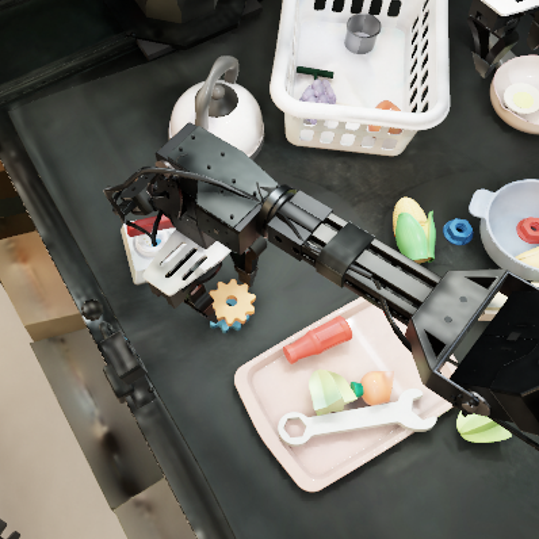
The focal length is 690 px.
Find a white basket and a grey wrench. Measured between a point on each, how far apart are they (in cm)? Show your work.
White basket: at (351, 119), depth ≈ 78.3 cm
Grey wrench: at (415, 423), depth ≈ 71.0 cm
Gap across the image ≈ 32.7 cm
Depth gap = 78.3 − 71.0 = 7.3 cm
Total distance = √(gap across the image² + depth gap²) = √(32.7² + 7.3²) = 33.5 cm
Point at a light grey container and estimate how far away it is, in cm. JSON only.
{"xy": [532, 199], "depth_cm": 82.3}
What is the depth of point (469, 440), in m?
0.70
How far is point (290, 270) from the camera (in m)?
0.82
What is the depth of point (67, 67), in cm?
95.4
